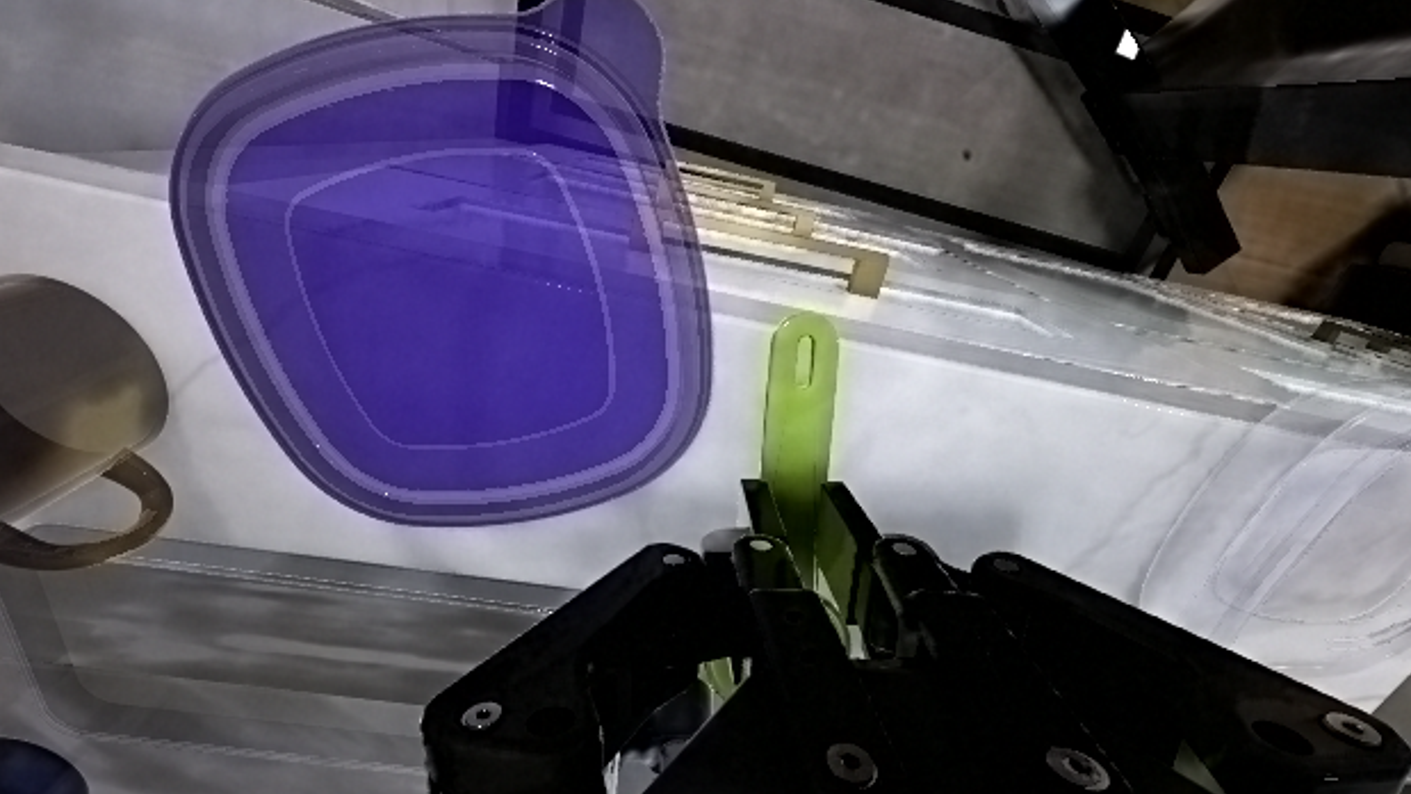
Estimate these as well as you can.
1. 25 cm: is the purple lid wider than that? Answer in JSON.
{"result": false}
2. what is distance of the purple lid to the camera
I need it in cm. Answer in JSON.
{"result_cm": 19.8}
